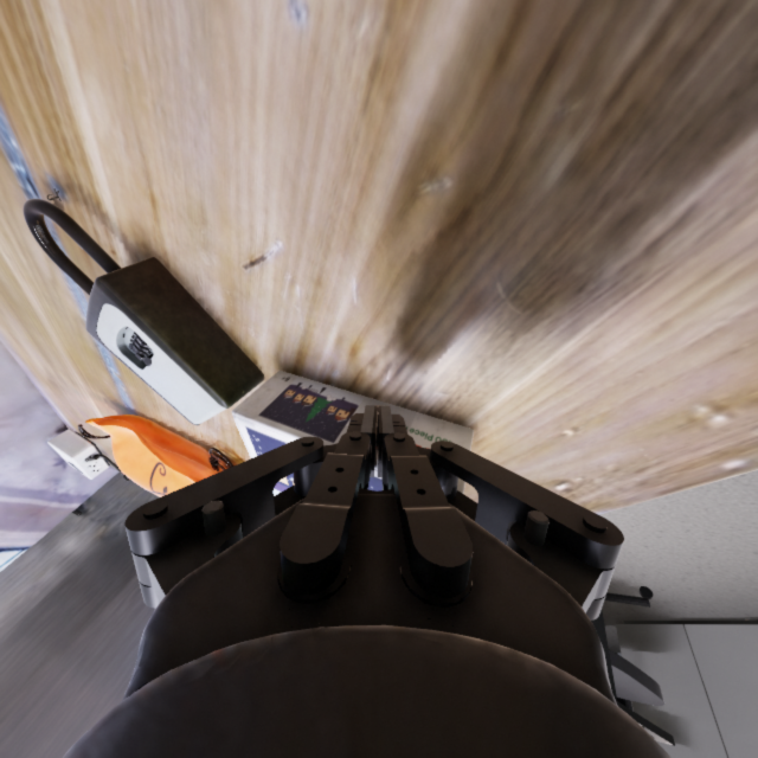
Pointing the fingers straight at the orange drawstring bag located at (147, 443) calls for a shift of 32.3 cm to the left and 12.5 cm down.
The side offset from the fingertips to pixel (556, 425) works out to 10.3 cm to the right.
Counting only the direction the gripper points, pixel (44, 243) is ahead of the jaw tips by 8.2 cm.
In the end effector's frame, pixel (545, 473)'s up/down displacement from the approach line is 4.4 cm down.
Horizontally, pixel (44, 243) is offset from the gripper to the left.
